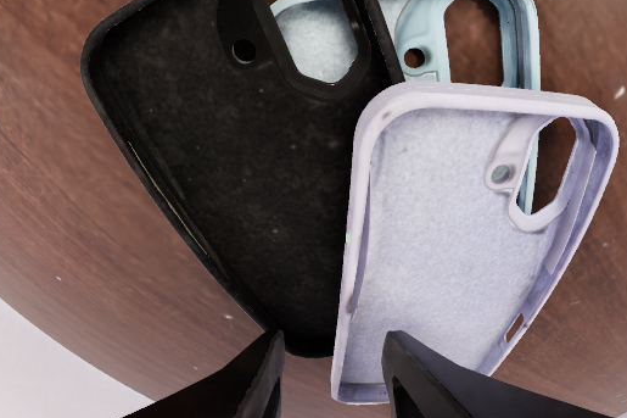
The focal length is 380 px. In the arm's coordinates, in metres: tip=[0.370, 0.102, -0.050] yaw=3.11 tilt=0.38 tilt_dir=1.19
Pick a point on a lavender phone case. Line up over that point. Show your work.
Lavender phone case: pixel (469, 289)
Spot straight below the gripper: (341, 278)
Offset right in the picture ≈ 0.046 m
Offset up in the picture ≈ 0.004 m
Picture right, in the arm's axes = (cos(yaw), sin(yaw)) = (cos(3.11), sin(3.11)) = (-1.000, 0.032)
Picture up, in the arm's axes = (-sin(yaw), cos(yaw)) = (-0.032, -1.000)
Move = offset right × picture right + offset up × picture up = 0.046 × (-1.000, 0.032) + 0.004 × (-0.032, -1.000) = (-0.046, -0.003) m
Goal = tip + move = (0.370, 0.102) + (-0.046, -0.003) = (0.324, 0.099) m
Length of the move = √((-0.046)² + (-0.003)²) = 0.046 m
Lined up to begin with (within 0.02 m)? 0.046 ≥ 0.02, so no
